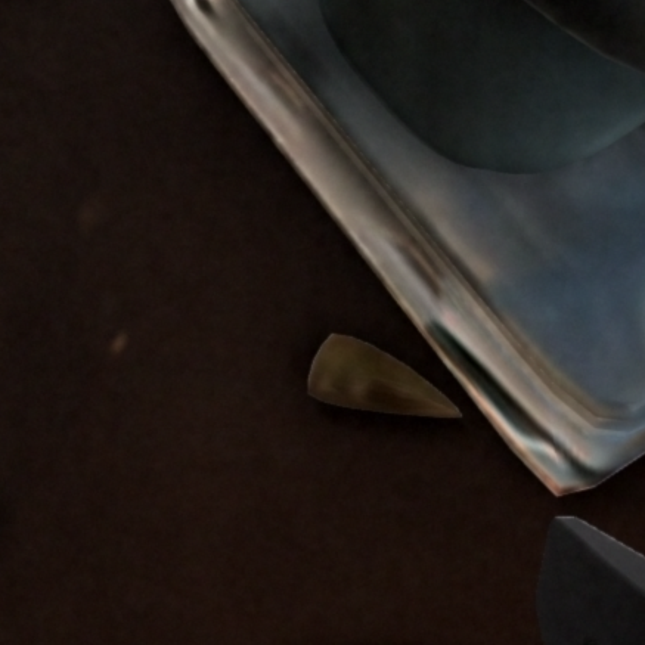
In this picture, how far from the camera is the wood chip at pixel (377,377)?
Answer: About 8.8 inches
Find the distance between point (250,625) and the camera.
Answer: About 8.5 inches
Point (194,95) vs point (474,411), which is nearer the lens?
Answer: Point (474,411)
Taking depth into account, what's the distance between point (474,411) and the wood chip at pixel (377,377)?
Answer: About 1.0 inches
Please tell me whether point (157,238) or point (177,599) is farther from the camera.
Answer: Point (157,238)
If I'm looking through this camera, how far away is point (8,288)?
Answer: About 10.0 inches
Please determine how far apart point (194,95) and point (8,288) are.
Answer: About 2.9 inches
